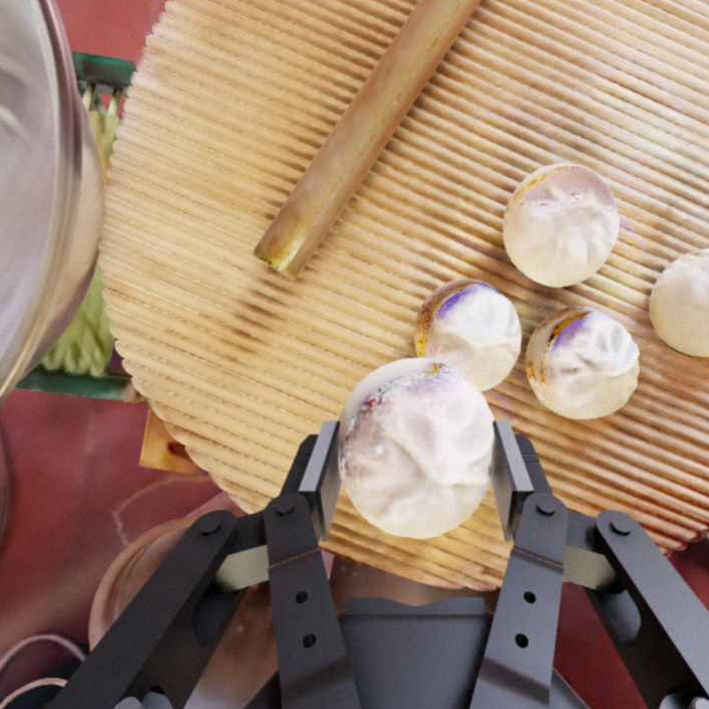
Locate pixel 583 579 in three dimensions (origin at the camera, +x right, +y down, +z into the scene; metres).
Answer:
(0.064, 0.062, 0.104)

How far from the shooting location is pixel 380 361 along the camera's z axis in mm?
244

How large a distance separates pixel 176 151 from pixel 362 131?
0.391 feet

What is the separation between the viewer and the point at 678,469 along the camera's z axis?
22.2 centimetres

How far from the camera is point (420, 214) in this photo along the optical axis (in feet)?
0.780

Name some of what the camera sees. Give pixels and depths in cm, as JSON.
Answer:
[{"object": "wooden rolling pin", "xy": [320, 203], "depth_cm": 21.8}, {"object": "dumpling", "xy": [402, 428], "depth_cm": 12.8}]

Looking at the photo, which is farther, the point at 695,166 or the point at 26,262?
the point at 26,262

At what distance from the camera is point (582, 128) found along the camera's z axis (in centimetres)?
22.3

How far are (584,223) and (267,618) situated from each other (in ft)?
1.881

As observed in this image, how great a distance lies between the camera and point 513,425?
0.235m

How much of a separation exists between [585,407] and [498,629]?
15.3cm

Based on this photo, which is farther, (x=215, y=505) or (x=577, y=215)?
(x=215, y=505)

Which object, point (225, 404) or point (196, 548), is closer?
point (196, 548)

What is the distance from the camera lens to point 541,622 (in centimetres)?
7.7

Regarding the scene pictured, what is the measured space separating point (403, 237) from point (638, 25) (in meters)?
0.207

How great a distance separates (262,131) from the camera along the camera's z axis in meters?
0.249

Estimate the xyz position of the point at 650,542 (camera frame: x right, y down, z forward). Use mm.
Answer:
(76, 48, 93)

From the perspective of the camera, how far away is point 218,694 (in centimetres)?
44.4
